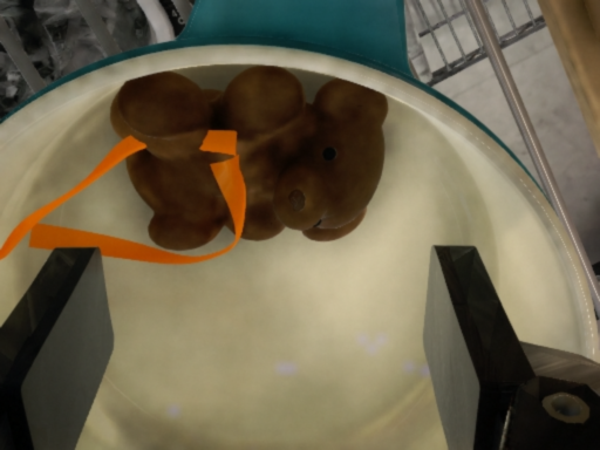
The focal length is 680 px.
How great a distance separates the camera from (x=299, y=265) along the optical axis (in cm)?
17.3

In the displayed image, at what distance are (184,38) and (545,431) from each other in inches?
2.93

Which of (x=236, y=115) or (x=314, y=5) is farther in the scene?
(x=236, y=115)

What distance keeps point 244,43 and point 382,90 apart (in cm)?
2.2

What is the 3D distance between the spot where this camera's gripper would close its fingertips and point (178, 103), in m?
0.04

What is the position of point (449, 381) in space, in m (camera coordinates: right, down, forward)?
(0.022, 0.023, 0.101)

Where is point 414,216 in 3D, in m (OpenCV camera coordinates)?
(0.028, -0.002, 0.169)

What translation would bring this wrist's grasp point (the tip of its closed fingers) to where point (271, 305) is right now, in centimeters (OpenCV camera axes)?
(-0.2, 1.0, 5.2)

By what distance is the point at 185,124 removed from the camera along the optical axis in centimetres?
12.6

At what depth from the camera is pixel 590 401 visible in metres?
0.08

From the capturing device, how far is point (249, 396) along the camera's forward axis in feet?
0.61

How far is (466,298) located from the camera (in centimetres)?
9.9

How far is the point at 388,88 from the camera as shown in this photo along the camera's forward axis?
0.10 meters

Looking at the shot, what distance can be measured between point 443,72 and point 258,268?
2.059ft

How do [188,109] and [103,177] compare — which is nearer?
[188,109]

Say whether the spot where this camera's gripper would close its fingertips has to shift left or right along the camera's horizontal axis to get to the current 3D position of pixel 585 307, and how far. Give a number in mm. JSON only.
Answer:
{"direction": "right", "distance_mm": 53}

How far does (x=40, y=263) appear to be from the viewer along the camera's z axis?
0.17 metres

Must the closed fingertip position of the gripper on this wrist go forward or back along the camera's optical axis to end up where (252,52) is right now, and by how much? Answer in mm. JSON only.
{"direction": "back", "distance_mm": 24}

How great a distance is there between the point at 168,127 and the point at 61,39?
53.5cm

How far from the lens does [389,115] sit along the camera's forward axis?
159 mm

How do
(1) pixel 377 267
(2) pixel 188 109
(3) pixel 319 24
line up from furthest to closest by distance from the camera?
(1) pixel 377 267
(2) pixel 188 109
(3) pixel 319 24

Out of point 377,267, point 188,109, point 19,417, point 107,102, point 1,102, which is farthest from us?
point 1,102

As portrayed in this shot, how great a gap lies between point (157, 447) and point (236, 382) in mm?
28

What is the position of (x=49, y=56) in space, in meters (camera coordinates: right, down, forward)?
(-0.238, -0.160, 0.647)

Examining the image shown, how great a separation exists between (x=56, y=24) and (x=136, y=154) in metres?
0.52

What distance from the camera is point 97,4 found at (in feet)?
1.98

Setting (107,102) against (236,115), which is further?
(107,102)
